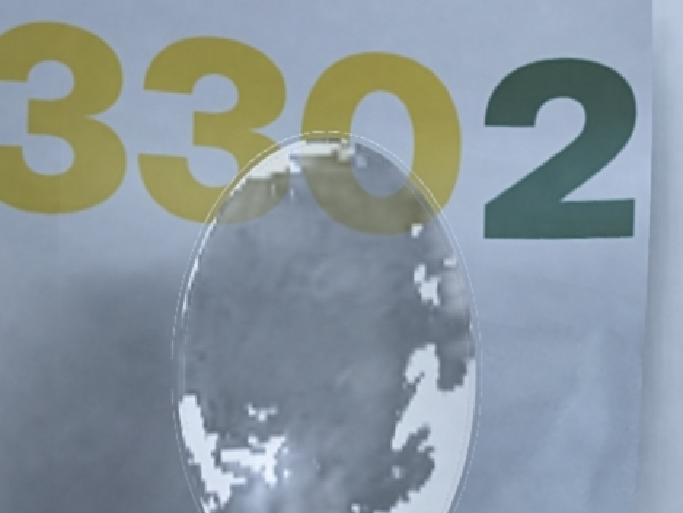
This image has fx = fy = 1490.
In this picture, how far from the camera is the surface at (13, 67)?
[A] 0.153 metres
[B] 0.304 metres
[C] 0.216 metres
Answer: [C] 0.216 metres
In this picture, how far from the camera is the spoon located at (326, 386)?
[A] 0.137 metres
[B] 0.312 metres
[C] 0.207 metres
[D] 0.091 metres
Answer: [A] 0.137 metres
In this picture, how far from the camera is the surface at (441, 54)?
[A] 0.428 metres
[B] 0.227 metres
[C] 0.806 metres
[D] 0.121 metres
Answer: [B] 0.227 metres
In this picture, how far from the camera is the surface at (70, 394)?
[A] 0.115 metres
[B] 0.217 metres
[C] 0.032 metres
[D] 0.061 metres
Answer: [B] 0.217 metres
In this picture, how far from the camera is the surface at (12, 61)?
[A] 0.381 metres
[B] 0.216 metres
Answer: [B] 0.216 metres
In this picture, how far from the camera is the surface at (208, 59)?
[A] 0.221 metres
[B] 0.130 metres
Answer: [A] 0.221 metres
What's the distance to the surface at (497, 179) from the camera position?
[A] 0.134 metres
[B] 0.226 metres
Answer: [B] 0.226 metres
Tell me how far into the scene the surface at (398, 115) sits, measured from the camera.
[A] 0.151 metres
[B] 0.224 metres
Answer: [B] 0.224 metres
